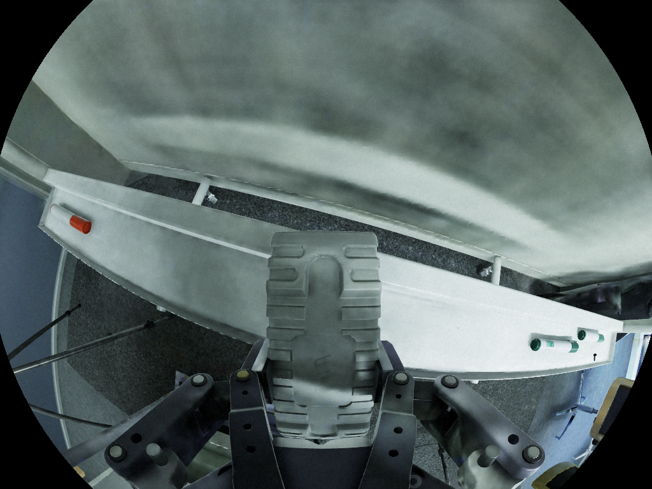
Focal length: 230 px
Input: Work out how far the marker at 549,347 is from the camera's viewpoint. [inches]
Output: about 7.1 inches
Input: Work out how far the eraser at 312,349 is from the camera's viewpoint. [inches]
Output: about 3.8 inches
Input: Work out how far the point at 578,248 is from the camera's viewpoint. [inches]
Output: about 19.0 inches
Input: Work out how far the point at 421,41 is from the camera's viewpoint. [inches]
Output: about 7.8 inches
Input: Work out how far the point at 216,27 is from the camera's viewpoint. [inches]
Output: about 8.4 inches
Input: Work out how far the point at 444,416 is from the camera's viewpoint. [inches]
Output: about 2.9 inches
